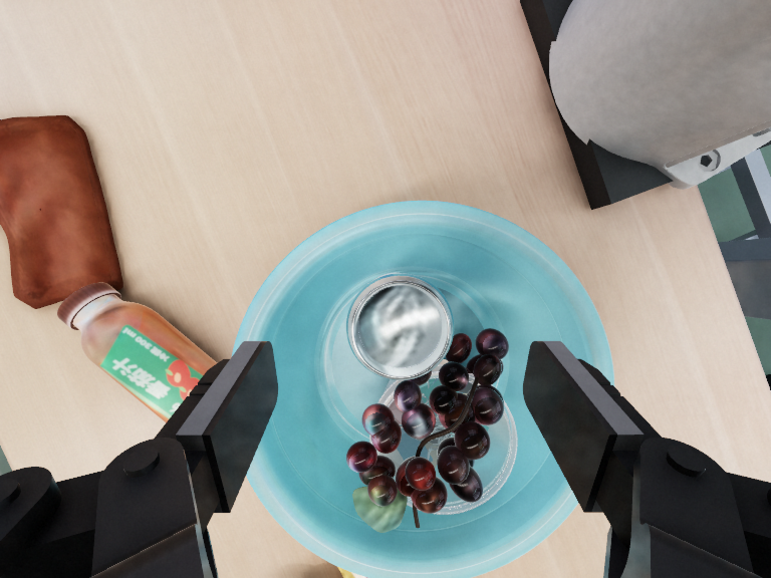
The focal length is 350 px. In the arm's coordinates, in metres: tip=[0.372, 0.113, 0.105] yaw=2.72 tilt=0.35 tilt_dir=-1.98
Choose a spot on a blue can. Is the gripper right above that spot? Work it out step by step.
Blue can: at (379, 324)
Going straight down, the gripper lands at: (395, 327)
Error right in the picture ≈ -0.008 m
Error up in the picture ≈ 0.002 m
Picture right, in the arm's axes = (cos(yaw), sin(yaw)) = (cos(2.72), sin(2.72)) = (-0.912, 0.409)
Picture up, in the arm's axes = (-sin(yaw), cos(yaw)) = (-0.409, -0.912)
Move = error right × picture right + error up × picture up = -0.008 × (-0.912, 0.409) + 0.002 × (-0.409, -0.912) = (0.006, -0.005) m
Target = tip + move = (0.372, 0.113) + (0.006, -0.005) = (0.378, 0.108) m
Distance to move = √(0.006² + (-0.005)²) = 0.008 m
Lined up (within 0.02 m)? 0.008 < 0.02, so yes
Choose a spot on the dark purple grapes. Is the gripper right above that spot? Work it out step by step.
Dark purple grapes: at (464, 421)
Going straight down, the gripper lands at: (395, 327)
Error right in the picture ≈ 0.040 m
Error up in the picture ≈ -0.057 m
Picture right, in the arm's axes = (cos(yaw), sin(yaw)) = (cos(2.72), sin(2.72)) = (-0.912, 0.409)
Picture up, in the arm's axes = (-sin(yaw), cos(yaw)) = (-0.409, -0.912)
Move = error right × picture right + error up × picture up = 0.040 × (-0.912, 0.409) + (-0.057) × (-0.409, -0.912) = (-0.013, 0.068) m
Target = tip + move = (0.372, 0.113) + (-0.013, 0.068) = (0.359, 0.181) m
Distance to move = √((-0.013)² + 0.068²) = 0.069 m
Lined up (within 0.02 m)? 0.069 ≥ 0.02, so no
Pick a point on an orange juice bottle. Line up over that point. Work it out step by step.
Orange juice bottle: at (159, 353)
Going straight down, the gripper lands at: (395, 327)
Error right in the picture ≈ -0.162 m
Error up in the picture ≈ -0.029 m
Picture right, in the arm's axes = (cos(yaw), sin(yaw)) = (cos(2.72), sin(2.72)) = (-0.912, 0.409)
Picture up, in the arm's axes = (-sin(yaw), cos(yaw)) = (-0.409, -0.912)
Move = error right × picture right + error up × picture up = -0.162 × (-0.912, 0.409) + (-0.029) × (-0.409, -0.912) = (0.160, -0.040) m
Target = tip + move = (0.372, 0.113) + (0.160, -0.040) = (0.532, 0.073) m
Distance to move = √(0.160² + (-0.040)²) = 0.165 m
Lined up before the move (within 0.02 m)? 0.165 ≥ 0.02, so no
